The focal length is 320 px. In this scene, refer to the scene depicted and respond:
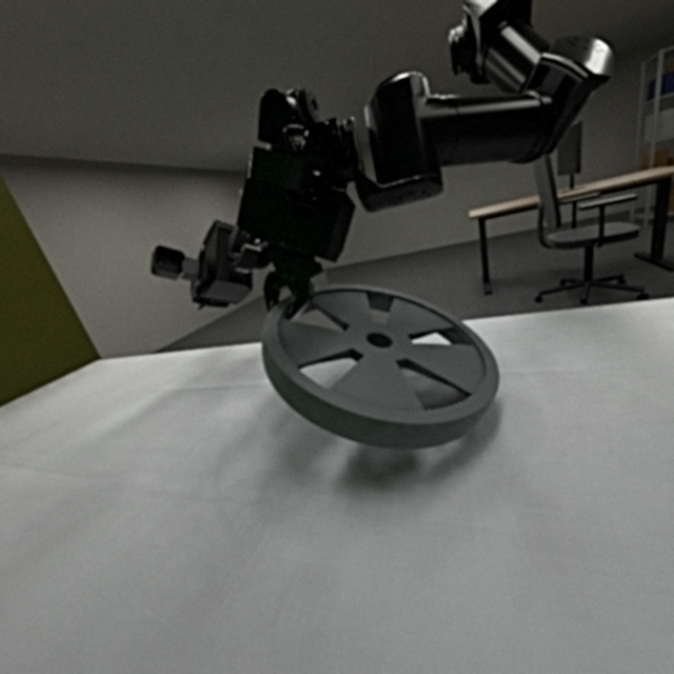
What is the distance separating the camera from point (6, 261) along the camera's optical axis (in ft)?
2.942

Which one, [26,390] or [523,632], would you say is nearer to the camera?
[523,632]

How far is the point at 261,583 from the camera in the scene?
246mm

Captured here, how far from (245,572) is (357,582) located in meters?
0.094

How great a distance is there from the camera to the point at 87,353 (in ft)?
3.491

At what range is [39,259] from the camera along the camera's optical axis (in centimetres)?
96.7

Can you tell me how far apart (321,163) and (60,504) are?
1.712ft

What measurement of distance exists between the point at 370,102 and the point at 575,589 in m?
0.470

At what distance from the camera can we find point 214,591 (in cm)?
24.9

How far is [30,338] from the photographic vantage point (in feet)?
3.043

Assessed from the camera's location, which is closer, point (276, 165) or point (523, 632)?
point (523, 632)

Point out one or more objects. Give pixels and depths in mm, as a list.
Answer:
- gray spoked wheel (377, 379): 330 mm

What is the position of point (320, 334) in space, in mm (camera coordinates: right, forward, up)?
(-20, 386, 3)

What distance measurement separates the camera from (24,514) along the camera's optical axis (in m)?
0.397

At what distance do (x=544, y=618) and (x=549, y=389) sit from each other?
25.5cm

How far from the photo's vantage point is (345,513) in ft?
0.939

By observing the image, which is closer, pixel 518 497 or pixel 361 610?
pixel 361 610

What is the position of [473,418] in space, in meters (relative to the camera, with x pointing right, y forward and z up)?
(0.132, 0.305, -0.079)
